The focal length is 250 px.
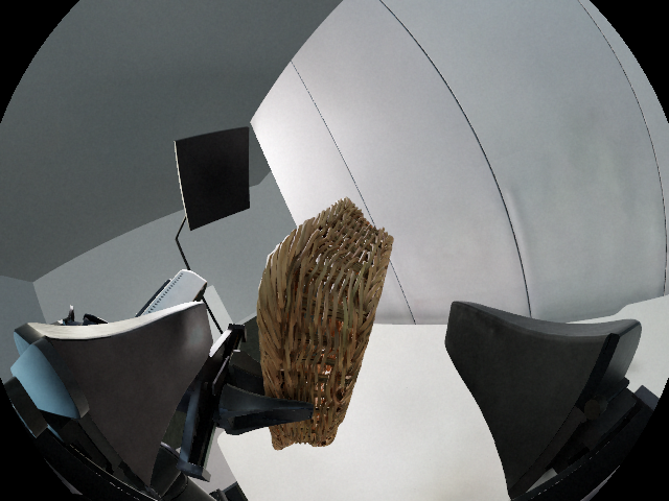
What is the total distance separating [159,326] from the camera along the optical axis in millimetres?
60

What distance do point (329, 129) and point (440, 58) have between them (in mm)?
411

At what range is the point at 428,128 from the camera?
0.515 meters

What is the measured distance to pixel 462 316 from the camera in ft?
0.264

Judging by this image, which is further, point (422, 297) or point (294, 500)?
point (422, 297)

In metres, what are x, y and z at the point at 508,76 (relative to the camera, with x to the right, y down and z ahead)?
(0.359, -0.359, 0.328)

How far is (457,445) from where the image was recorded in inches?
11.32

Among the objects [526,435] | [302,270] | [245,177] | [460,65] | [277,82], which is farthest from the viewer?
[245,177]

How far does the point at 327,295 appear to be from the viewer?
5.65 inches

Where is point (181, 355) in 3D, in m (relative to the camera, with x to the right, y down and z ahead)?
(-0.054, 0.037, 0.069)

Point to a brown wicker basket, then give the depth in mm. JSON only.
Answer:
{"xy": [361, 277], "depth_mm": 150}

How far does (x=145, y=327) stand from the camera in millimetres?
54

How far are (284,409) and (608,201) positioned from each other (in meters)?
0.647

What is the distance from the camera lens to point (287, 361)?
0.149 meters

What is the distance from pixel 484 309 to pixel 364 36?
740mm

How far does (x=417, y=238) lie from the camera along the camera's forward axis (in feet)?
2.189

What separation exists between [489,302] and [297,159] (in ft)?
2.655

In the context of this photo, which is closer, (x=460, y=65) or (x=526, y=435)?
(x=526, y=435)
